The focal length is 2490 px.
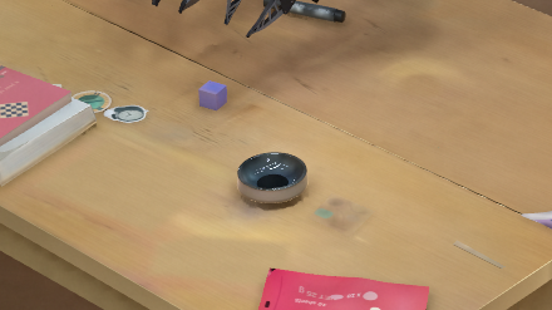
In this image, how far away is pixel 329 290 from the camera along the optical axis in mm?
3135

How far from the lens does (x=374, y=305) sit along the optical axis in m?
3.100

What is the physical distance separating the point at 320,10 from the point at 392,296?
75.3cm

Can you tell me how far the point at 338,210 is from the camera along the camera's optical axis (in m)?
3.305

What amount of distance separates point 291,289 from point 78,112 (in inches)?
20.25

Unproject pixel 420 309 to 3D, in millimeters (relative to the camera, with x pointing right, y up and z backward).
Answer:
(180, -191, -3086)

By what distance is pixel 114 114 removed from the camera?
11.602 ft

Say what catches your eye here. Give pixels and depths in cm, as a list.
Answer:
- red packet (348, 296): 312.0 cm
- dark dish (277, 173): 336.7 cm
- purple cube (215, 102): 353.2 cm
- dark marker (299, 10): 376.4 cm
- translucent square (340, 210): 330.5 cm

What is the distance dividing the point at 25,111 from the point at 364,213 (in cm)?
50.8

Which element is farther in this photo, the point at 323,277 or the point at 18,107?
the point at 18,107

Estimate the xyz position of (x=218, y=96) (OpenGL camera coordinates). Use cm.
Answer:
(-8.1, 8.4, -353.3)

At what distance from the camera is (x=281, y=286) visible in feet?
10.287

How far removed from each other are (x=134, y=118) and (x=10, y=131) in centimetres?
20.3

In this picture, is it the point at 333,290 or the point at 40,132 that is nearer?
the point at 333,290

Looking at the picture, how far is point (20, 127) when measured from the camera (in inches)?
134.79

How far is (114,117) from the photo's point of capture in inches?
138.99

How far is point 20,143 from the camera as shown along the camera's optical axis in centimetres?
340.5

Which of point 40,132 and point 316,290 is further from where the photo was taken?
point 40,132
